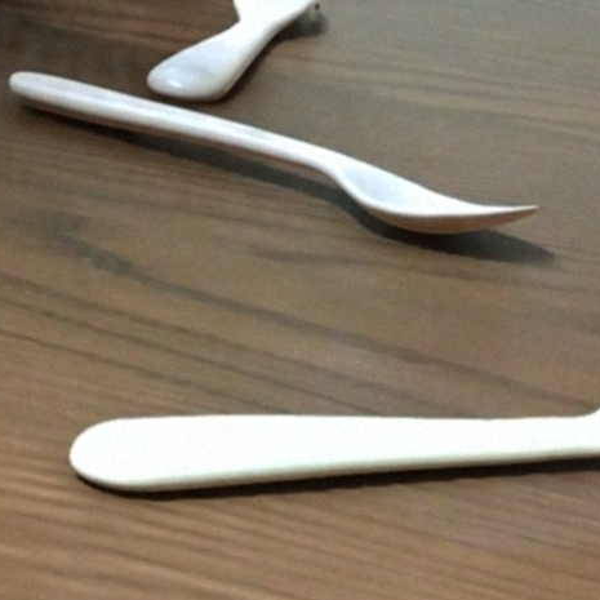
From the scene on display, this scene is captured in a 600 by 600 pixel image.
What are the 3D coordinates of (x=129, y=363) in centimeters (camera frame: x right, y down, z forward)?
(-3.3, 1.2, 48.1)

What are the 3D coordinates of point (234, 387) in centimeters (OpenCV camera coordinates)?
(-1.3, 1.7, 47.5)

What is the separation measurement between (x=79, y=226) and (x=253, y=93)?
0.519 ft

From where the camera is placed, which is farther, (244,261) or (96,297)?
(244,261)

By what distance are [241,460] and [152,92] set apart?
28.9 cm

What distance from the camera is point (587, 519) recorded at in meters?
0.434

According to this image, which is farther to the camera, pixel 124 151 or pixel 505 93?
pixel 505 93

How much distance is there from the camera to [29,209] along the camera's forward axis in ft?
1.874

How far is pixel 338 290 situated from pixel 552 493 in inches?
4.39

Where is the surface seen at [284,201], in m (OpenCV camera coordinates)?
(-0.004, -0.024, 0.606)

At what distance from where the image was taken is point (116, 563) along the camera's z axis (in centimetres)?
39.2

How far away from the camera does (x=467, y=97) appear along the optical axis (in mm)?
743

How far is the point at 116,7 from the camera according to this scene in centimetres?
80.3

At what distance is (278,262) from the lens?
55.7 cm

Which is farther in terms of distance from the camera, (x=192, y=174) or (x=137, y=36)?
(x=137, y=36)

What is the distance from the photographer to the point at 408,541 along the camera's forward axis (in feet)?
1.361

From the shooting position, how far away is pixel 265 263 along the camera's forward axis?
1.820ft

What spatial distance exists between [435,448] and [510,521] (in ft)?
0.069

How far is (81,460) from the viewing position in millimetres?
419

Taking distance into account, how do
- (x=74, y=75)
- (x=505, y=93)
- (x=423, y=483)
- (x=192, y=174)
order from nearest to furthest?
1. (x=423, y=483)
2. (x=192, y=174)
3. (x=74, y=75)
4. (x=505, y=93)

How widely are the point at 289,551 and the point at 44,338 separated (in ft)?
0.336

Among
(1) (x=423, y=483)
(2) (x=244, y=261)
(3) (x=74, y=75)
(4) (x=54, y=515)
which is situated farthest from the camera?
(3) (x=74, y=75)

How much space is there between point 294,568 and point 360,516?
27 millimetres
